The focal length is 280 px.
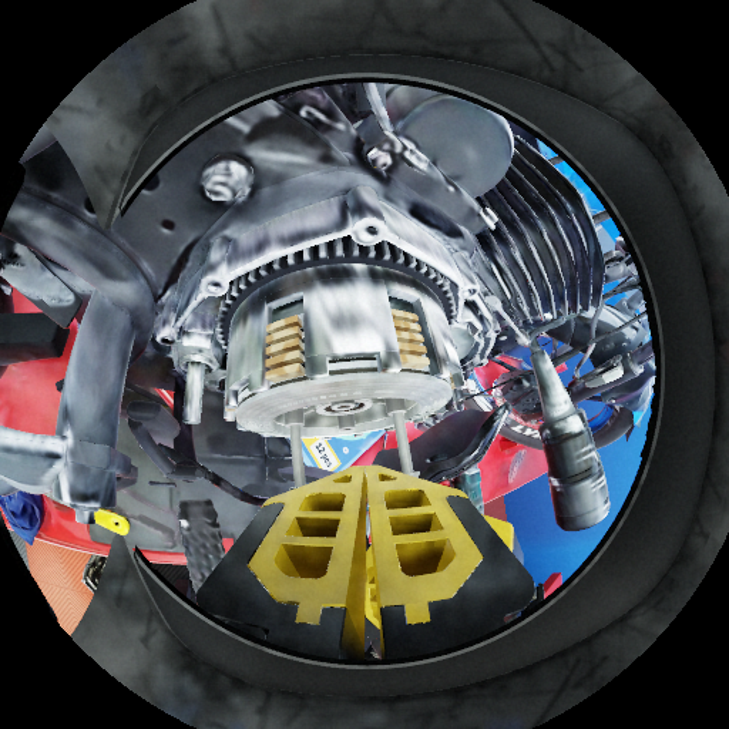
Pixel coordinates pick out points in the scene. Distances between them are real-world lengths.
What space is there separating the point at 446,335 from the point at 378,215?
0.055 metres

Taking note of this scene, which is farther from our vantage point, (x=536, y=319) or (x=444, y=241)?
(x=536, y=319)

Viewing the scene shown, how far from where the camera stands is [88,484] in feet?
0.201

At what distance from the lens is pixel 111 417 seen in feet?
0.271

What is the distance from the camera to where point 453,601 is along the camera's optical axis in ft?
0.097

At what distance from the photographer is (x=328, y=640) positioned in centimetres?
2.4

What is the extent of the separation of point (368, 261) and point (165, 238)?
0.097 meters

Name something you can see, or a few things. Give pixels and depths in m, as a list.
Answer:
- long silver bolt [295, 447]: 0.128 m
- clutch basket [365, 292]: 0.096 m

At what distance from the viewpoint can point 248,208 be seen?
0.094 metres

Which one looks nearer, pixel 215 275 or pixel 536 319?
pixel 215 275

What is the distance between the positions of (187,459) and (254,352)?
15.7 cm

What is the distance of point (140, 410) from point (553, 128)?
0.669ft

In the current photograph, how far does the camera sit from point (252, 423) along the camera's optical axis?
4.85 inches

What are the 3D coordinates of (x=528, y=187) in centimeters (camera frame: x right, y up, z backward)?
(9.4, 10.2, -11.6)

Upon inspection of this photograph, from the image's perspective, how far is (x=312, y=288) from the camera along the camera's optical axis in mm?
95

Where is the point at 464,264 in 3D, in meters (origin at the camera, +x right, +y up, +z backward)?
(0.051, 0.051, -0.129)

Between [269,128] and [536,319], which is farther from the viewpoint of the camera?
[536,319]

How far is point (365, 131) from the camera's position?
9.7 centimetres
